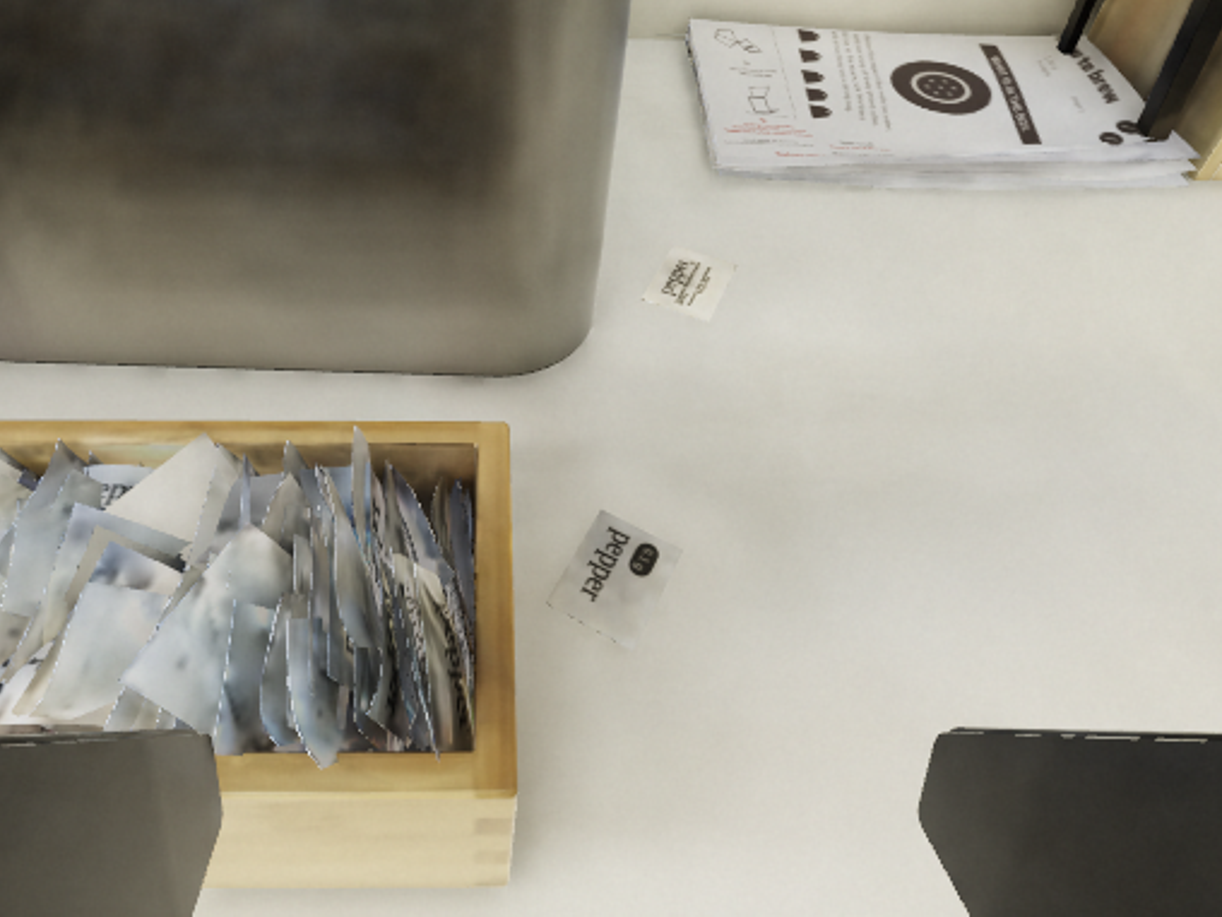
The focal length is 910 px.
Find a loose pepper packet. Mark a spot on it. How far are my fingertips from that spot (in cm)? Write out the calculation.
Where the fingertips would meet: at (572, 771), depth ≈ 9.2 cm
Loose pepper packet: at (609, 559), depth ≈ 26.5 cm
Forward = object depth - fingertip depth = 26.5 - 9.2 = 17.3 cm
Right of the fingertips ≈ 2.8 cm
Down from the fingertips ≈ 0.9 cm
Straight-line distance = √(forward² + right² + down²) = √(17.3² + 2.8² + 0.9²) = 17.5 cm
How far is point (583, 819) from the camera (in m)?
0.218
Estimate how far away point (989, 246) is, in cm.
36.5
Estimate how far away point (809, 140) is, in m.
0.403
